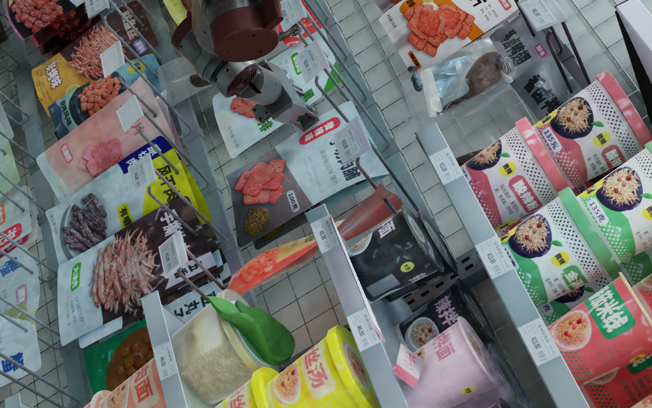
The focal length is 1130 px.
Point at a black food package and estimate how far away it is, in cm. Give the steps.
Location: (403, 240)
Edge pixels: (380, 225), (406, 285)
Size in pixels = sqrt((406 - 380)^2 + (285 - 225)^2) = 65 px
Real size: about 8.1 cm
Depth = focal length * real size / size in pixels = 1130 * 8.1 / 65 = 140.8 cm
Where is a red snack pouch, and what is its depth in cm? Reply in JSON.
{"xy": [302, 247], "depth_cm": 153.7}
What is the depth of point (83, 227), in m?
1.896
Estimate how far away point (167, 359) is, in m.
1.411
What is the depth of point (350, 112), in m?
1.771
